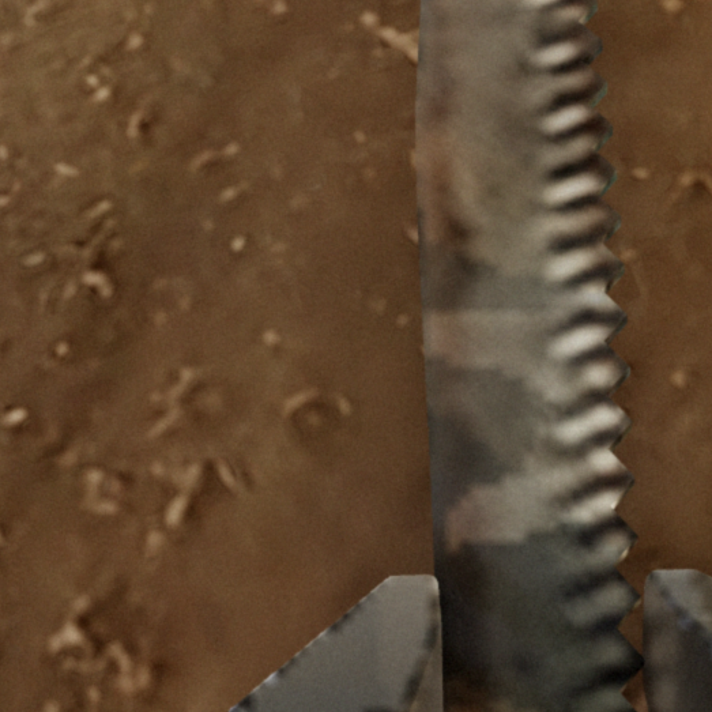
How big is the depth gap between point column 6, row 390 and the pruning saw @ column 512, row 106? 6.3 centimetres.
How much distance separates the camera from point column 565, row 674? 10.9 centimetres.
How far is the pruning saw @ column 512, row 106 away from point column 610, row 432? 3.8 centimetres.
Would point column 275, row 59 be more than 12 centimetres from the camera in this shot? Yes.
